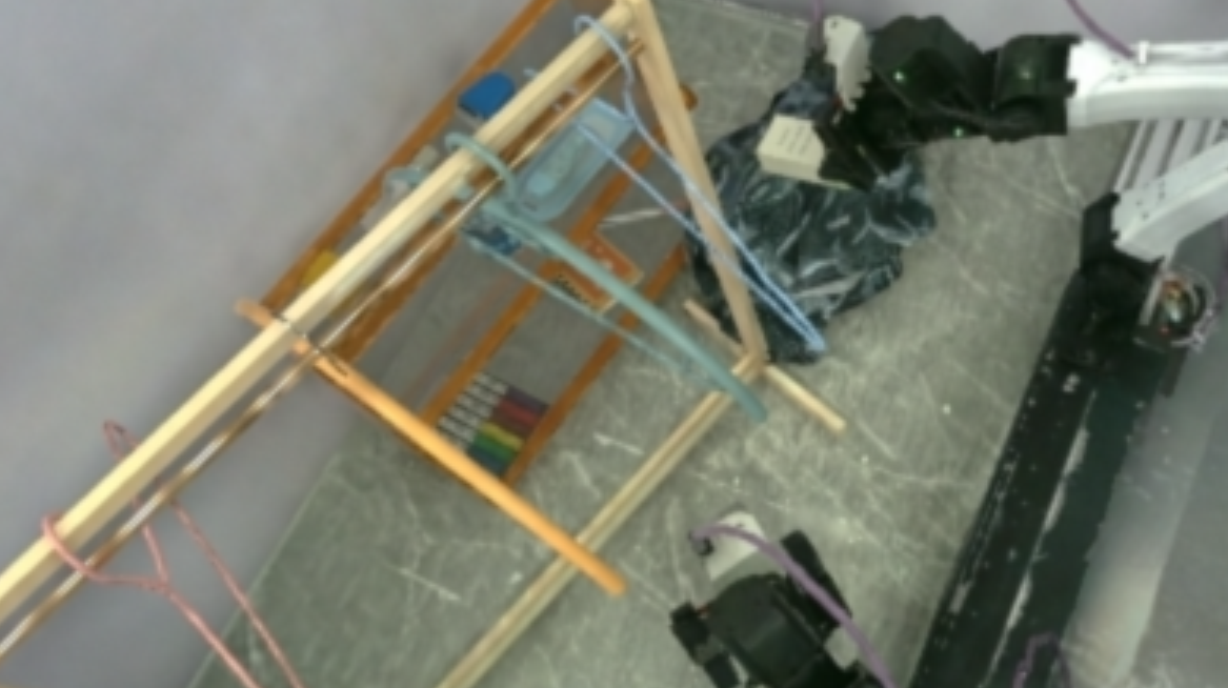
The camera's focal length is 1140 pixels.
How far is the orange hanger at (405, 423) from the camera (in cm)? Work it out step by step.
Physical size ≈ 36.2 cm
Opposite edges: (239, 300), (628, 589)
Apparent size = sqrt((628 - 239)^2 + (589 - 300)^2) = 485 px
Depth = focal length * physical size / apparent size = 1140 * 36.2 / 485 = 85.1 cm
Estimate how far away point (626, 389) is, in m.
1.32
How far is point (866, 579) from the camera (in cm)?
119.4
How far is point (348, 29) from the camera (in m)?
1.13
